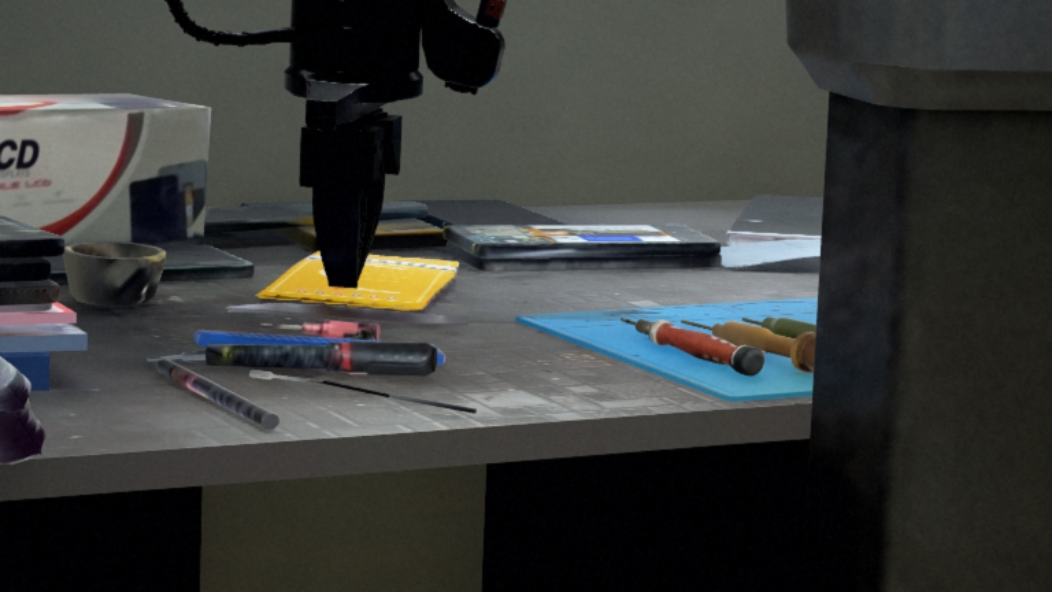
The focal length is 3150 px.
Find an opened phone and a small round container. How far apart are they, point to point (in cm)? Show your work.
Opened phone: at (493, 239), depth: about 194.0 cm
Small round container: at (119, 262), depth: about 174.2 cm
Offset in the image plane: about 20.6 cm
Depth offset = 194.0 - 174.2 = 19.8 cm
Distance = sqrt(offset in the image plane^2 + depth offset^2) = sqrt(20.6^2 + 19.8^2) = 28.6 cm
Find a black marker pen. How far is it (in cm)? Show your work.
Location: (306, 355)
Opposite edges: (205, 357), (346, 357)
Span in pixels = 346 - 205 = 141 px
Physical span: about 7.3 cm
Distance = focal length * physical span / span in pixels = 3150 * 7.3 / 141 = 163.1 cm
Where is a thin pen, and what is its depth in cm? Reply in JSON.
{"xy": [206, 385], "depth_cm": 152.1}
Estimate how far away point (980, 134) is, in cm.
142.6
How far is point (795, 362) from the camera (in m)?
1.631
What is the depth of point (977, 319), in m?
1.442
